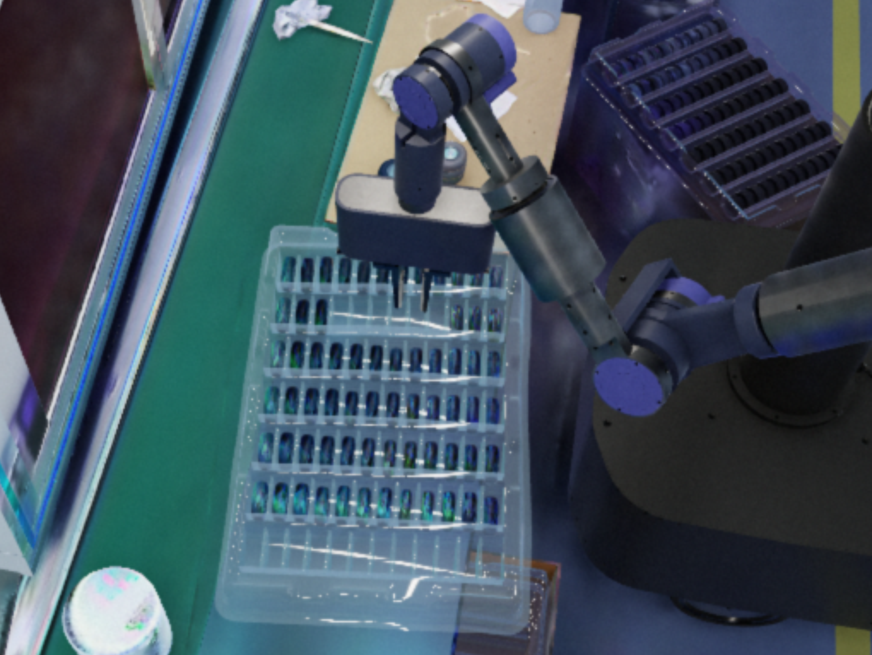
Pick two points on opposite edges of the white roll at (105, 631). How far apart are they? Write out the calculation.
Real size ≈ 9.6 cm
Endpoints: (73, 648), (162, 604)
Apparent size = √((162 - 73)² + (648 - 604)²) = 99 px
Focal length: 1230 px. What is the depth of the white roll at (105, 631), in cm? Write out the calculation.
Distance from the camera = focal length · real size / apparent size = 1230 · 9.6 / 99 = 119.3 cm
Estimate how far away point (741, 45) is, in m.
2.408
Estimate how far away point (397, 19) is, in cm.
173.9
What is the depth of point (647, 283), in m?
1.223
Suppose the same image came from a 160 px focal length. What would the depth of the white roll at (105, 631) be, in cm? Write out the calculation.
Distance from the camera = focal length · real size / apparent size = 160 · 9.6 / 99 = 15.5 cm
